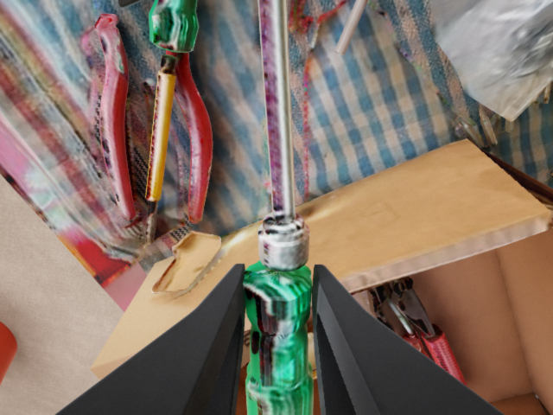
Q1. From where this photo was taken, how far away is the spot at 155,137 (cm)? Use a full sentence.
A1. The spot at 155,137 has a depth from the camera of 19.1 centimetres.

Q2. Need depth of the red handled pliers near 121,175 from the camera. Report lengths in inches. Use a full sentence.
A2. The camera is separated from the red handled pliers near 121,175 by 8.4 inches.

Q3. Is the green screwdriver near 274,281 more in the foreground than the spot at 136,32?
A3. Yes

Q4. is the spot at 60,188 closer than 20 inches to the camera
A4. Yes

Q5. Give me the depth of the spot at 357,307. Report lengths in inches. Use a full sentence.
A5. Looking through the camera, the spot at 357,307 is about 3.3 inches away.

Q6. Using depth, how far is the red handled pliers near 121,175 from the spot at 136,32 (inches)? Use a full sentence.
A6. The distance of the red handled pliers near 121,175 from the spot at 136,32 is about 3.0 inches.

